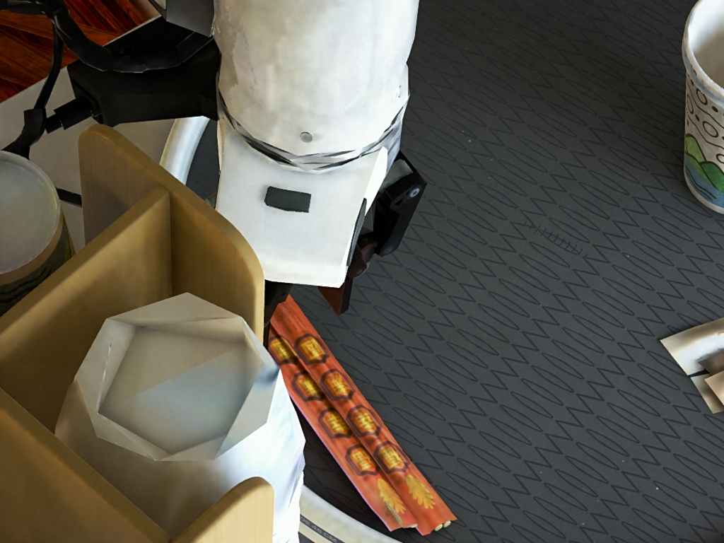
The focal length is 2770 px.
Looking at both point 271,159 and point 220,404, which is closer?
point 220,404

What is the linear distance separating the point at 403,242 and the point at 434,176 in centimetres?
4.9

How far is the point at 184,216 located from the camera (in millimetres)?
1036

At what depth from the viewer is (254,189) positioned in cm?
127.0

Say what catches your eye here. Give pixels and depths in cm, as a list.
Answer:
- chopstick pack (325, 413): 147.5 cm
- orange chopstick packets (402, 480): 146.0 cm

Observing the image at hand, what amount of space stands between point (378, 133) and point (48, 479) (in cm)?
33.1

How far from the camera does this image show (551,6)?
1.641 meters

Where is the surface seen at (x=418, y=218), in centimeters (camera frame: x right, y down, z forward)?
(3.2, -3.0, 155.7)

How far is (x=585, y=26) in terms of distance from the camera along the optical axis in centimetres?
163.4

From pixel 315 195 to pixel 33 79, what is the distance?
55.5cm

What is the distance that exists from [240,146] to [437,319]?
0.907 feet

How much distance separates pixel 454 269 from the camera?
1.539 metres

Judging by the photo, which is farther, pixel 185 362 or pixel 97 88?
pixel 97 88

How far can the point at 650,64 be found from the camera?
1621mm

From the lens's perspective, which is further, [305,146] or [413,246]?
[413,246]

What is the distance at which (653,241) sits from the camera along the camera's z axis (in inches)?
61.18

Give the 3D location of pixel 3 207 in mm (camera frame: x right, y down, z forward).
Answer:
(-136, -24, 1055)

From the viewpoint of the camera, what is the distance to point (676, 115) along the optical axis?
1.602m
